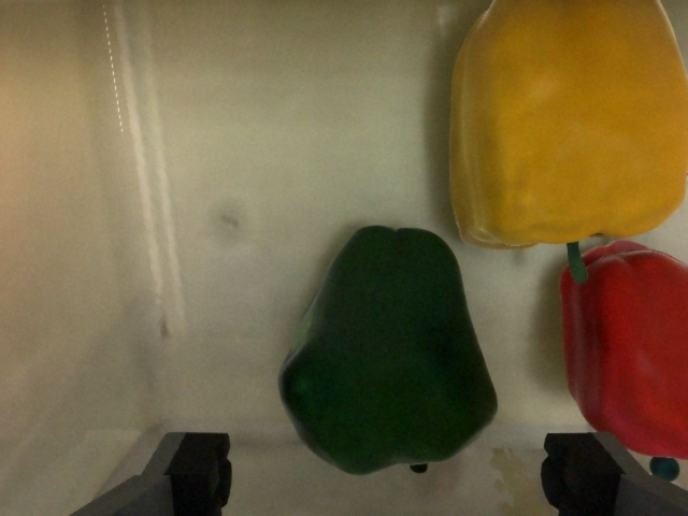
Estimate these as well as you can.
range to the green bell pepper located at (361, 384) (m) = 0.157
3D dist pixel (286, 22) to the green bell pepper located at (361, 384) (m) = 0.136
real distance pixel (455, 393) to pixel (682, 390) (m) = 0.081
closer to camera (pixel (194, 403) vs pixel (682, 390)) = pixel (682, 390)
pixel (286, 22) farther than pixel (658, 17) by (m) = 0.045
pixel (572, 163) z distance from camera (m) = 0.134
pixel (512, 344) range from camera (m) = 0.220
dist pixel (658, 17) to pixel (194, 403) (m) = 0.235
